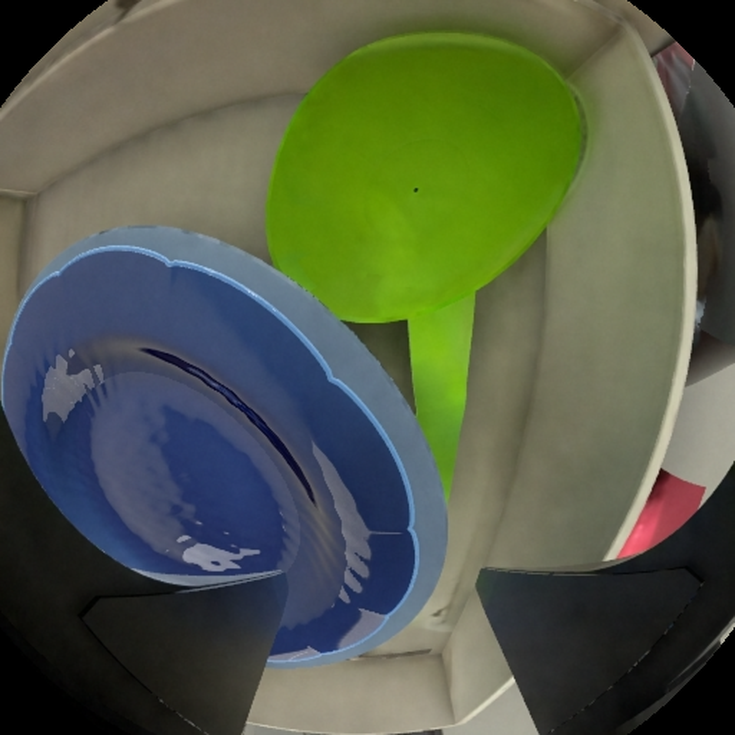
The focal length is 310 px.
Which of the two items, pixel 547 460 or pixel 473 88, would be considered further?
pixel 547 460

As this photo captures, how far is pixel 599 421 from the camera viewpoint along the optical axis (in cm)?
8.3

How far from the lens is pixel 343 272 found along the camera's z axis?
4.08 inches

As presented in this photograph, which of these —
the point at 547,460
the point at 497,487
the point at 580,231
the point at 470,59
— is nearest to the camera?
the point at 470,59

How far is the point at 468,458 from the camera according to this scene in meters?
0.138

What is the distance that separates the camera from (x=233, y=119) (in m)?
0.102

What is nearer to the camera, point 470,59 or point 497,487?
point 470,59

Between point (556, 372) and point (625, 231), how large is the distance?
0.064 m

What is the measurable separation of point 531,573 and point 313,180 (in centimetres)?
13.8

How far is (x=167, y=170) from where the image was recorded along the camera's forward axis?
0.345ft

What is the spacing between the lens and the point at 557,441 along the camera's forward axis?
0.107 m

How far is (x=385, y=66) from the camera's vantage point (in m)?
0.068

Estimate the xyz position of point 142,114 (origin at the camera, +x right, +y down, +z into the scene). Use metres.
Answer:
(-0.105, -0.118, 0.082)

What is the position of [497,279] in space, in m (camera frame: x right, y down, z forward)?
(0.055, -0.037, 0.120)

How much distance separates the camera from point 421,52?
0.207 ft

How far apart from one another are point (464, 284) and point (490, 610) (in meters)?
0.110

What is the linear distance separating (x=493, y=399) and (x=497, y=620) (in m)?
0.092
